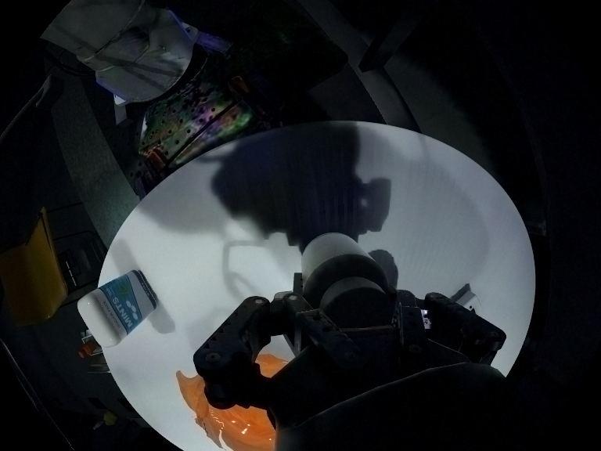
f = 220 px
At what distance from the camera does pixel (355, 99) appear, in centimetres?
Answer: Approximately 117.4 centimetres.
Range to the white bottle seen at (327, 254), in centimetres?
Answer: Approximately 13.8 centimetres.
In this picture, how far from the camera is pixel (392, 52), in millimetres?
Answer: Approximately 934 millimetres.
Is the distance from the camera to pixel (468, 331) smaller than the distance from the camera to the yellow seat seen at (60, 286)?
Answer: Yes.
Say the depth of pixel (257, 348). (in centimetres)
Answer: Approximately 10.1 centimetres.
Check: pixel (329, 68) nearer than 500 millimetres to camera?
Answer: Yes.
